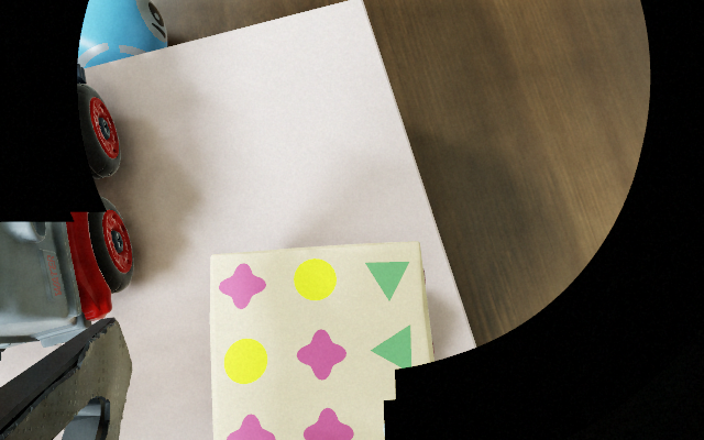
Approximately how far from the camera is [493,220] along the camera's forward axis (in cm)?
32.0

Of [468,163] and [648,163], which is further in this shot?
[468,163]

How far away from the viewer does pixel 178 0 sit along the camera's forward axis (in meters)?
0.354

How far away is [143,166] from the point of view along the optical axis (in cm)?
22.0

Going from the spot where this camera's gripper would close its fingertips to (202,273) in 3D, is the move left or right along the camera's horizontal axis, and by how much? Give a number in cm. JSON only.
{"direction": "left", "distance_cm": 5.0}

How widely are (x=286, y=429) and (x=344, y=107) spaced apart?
126 millimetres

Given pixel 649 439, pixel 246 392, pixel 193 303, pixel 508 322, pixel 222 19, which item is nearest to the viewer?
pixel 649 439

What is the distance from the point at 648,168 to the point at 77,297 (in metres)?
0.172

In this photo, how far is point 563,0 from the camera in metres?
0.352

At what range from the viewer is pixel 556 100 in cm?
33.7

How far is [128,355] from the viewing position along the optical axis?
0.113 m

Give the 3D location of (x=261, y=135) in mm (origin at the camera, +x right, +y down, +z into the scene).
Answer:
(-35, -32, 222)

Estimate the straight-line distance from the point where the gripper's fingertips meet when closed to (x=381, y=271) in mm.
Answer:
41

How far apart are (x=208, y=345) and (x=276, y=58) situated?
11.3 cm

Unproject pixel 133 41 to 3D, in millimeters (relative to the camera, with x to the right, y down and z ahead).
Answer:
(-111, -90, 295)

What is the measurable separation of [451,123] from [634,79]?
111mm

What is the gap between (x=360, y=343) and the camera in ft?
0.482

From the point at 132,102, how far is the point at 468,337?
0.154m

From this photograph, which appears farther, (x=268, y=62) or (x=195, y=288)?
(x=268, y=62)

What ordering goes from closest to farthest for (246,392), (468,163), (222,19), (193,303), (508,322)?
(246,392) < (193,303) < (508,322) < (468,163) < (222,19)

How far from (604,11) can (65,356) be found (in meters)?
0.356

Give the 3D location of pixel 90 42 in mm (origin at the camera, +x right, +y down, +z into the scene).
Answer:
(-129, -88, 287)

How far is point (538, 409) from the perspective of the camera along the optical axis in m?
0.017

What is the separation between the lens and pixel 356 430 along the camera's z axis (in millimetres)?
143

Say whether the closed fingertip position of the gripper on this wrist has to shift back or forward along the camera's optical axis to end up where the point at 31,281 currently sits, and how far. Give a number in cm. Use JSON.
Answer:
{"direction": "forward", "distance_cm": 3.6}

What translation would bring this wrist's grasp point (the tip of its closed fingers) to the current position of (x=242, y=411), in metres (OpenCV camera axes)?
(-0.023, 0.022, 0.029)

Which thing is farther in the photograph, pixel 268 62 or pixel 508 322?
pixel 508 322
